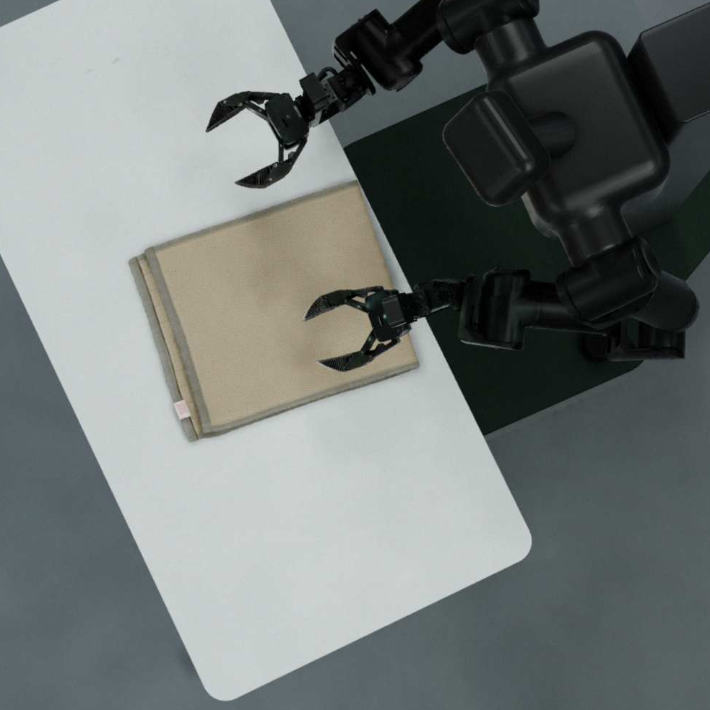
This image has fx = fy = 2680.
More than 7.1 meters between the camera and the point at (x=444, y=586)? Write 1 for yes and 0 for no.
0

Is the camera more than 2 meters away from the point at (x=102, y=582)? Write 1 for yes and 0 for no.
1

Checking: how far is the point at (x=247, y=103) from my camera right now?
~4.37 meters

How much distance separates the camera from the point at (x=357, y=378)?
~4.49 meters

